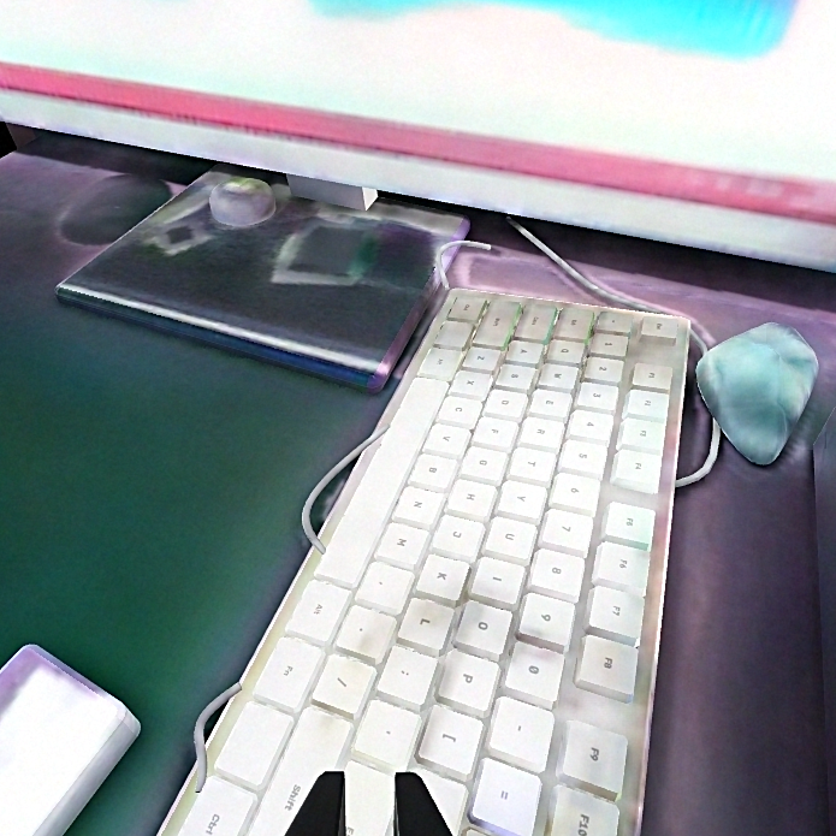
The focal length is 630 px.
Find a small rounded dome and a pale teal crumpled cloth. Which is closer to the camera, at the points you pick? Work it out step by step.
Small rounded dome: at (258, 205), depth ≈ 39.6 cm
Pale teal crumpled cloth: at (766, 381), depth ≈ 27.8 cm
Depths: 27.8 < 39.6
Answer: pale teal crumpled cloth
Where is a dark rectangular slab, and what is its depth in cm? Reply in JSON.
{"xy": [328, 276], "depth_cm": 36.3}
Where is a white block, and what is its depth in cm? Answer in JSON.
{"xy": [15, 810], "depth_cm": 17.4}
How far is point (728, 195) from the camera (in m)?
0.238
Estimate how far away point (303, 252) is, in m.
0.380
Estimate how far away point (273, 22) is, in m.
0.258
